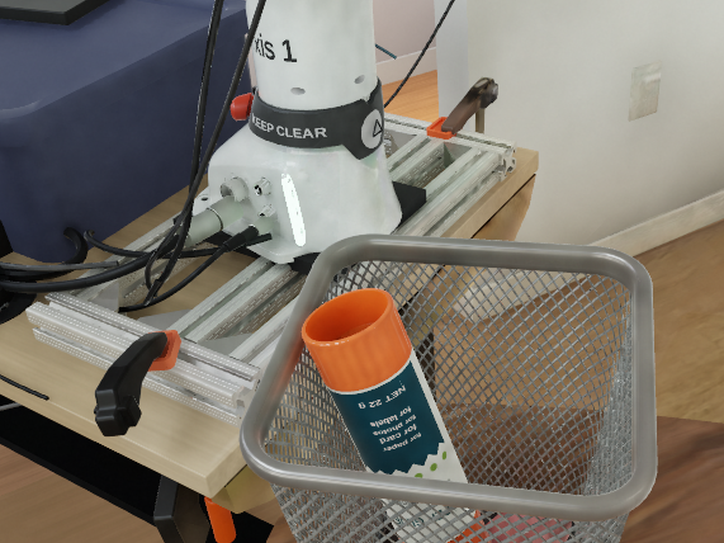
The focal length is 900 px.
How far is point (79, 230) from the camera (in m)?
0.949
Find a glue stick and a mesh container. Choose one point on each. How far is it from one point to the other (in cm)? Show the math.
Glue stick: at (389, 421), depth ≈ 24.8 cm
Mesh container: at (624, 466), depth ≈ 23.1 cm
Difference in the image plane ≈ 6.1 cm
Depth difference = 24.8 − 23.1 = 1.7 cm
Straight-line distance = √(difference in the image plane² + depth difference²) = √(6.1² + 1.7²) = 6.3 cm
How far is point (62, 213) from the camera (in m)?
0.925
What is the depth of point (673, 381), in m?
1.878
